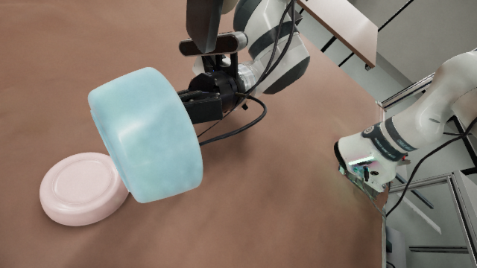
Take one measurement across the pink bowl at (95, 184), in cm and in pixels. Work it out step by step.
Actual span ≈ 11.2 cm
Edges: (64, 158), (97, 221)
Span in the image = √((97 - 64)² + (221 - 158)²) = 71 px
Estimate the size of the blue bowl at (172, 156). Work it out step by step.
Actual span ≈ 9.7 cm
Edges: (122, 75), (176, 194)
Span in the image = √((176 - 122)² + (194 - 75)²) = 131 px
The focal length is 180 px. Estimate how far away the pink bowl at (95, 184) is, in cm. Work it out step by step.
Distance = focal length · actual span / span in the image = 180 · 11.2 / 71 = 28.4 cm
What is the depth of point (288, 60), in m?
0.311
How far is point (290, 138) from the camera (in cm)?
58.9
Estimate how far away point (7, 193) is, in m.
0.263
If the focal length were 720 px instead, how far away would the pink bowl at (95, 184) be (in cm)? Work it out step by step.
Distance = focal length · actual span / span in the image = 720 · 11.2 / 71 = 113.6 cm
